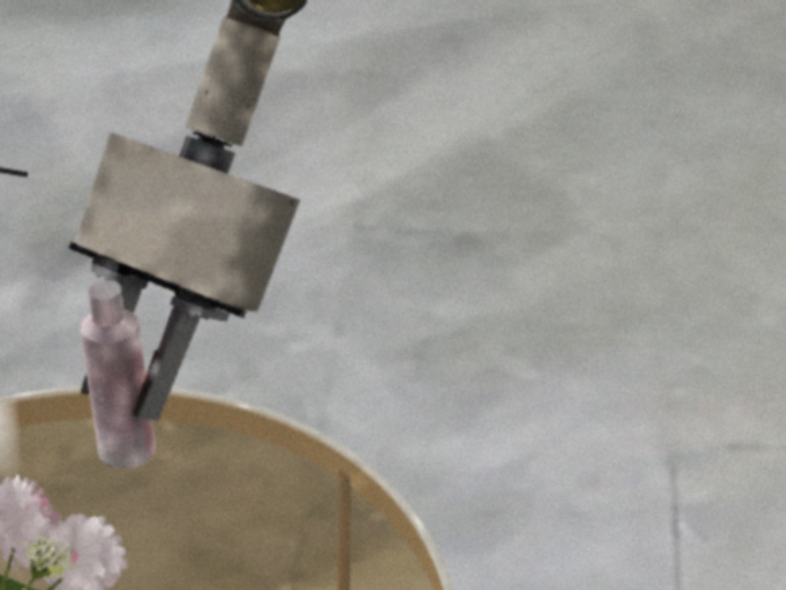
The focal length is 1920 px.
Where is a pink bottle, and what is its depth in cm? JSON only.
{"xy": [107, 389], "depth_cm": 130.9}
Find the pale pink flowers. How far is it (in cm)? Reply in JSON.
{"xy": [21, 519], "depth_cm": 142.4}
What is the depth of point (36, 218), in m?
2.693
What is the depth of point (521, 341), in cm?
240.9
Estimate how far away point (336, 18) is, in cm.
308.1
